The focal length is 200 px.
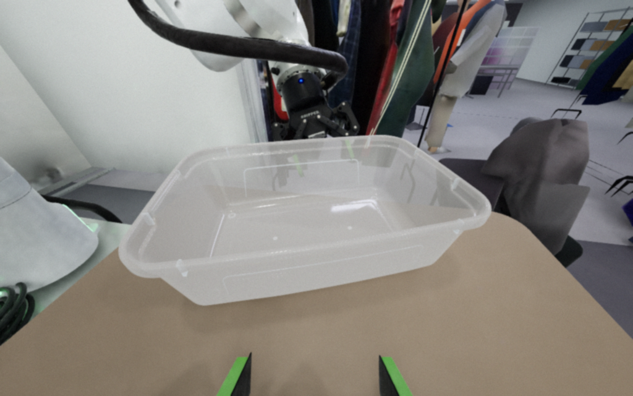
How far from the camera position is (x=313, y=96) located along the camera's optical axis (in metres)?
0.334

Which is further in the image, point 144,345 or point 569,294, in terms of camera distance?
point 569,294

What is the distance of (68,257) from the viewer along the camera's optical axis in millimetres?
364

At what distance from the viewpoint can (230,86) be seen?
1.528m

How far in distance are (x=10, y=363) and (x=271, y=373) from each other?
0.770ft

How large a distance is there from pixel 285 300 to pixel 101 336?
18.0 cm

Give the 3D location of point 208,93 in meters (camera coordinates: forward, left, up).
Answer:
(1.589, 0.862, 0.833)

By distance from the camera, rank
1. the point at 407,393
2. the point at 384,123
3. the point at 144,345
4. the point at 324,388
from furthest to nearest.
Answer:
the point at 384,123
the point at 144,345
the point at 324,388
the point at 407,393

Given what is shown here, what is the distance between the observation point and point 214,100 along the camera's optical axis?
1.616 m

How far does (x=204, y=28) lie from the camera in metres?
0.298

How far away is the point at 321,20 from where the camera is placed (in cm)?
104.9

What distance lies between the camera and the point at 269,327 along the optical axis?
0.663ft

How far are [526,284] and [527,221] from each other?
3.058 ft

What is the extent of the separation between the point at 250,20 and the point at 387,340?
438 mm

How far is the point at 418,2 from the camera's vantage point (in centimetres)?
92.5

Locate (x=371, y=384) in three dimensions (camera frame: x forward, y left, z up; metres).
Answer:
(0.168, -0.046, -0.156)
